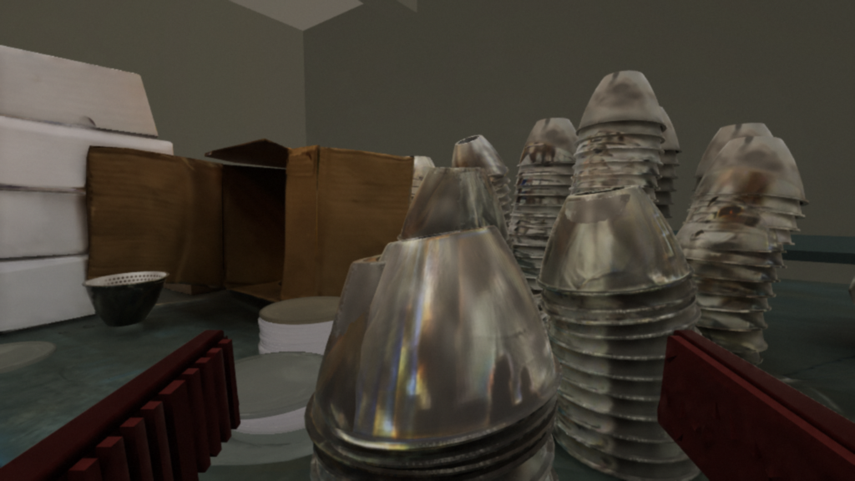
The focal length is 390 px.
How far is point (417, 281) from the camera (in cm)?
9.8
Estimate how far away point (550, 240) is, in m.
0.213
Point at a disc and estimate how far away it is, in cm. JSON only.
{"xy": [308, 314], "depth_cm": 32.8}
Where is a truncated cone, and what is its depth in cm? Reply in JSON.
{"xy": [428, 340], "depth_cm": 9.2}
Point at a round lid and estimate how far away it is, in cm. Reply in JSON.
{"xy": [270, 420], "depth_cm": 19.9}
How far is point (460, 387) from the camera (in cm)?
8.9
